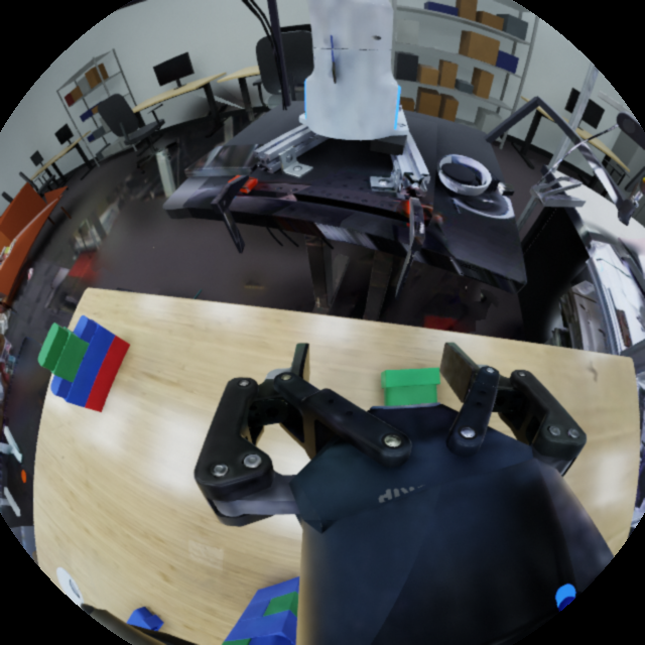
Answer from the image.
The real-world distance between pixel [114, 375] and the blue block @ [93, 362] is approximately 0.05 m.
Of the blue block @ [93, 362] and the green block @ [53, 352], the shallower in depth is the green block.
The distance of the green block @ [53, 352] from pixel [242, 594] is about 0.39 m.
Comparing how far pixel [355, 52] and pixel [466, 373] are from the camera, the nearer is pixel [466, 373].
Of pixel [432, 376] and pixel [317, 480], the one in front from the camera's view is pixel [317, 480].
